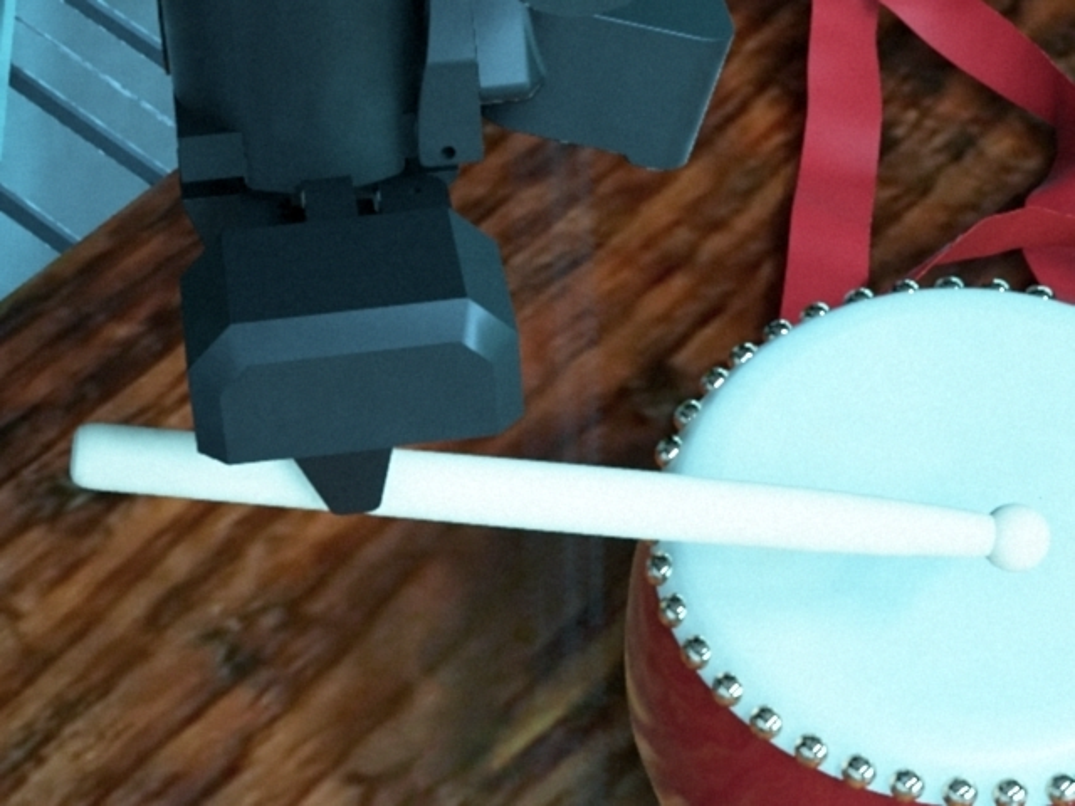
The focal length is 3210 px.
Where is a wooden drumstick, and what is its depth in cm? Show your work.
Position in the image: (677, 509)
Endpoints: (707, 543), (713, 477)
Span in pixels = sqrt((713 - 707)**2 + (543 - 477)**2) = 66 px
Physical span ~ 1.5 cm
Depth = focal length * physical span / span in pixels = 3210 * 1.5 / 66 = 73.0 cm
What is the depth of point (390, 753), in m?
0.904
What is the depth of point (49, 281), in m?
1.024
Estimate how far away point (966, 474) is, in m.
0.810
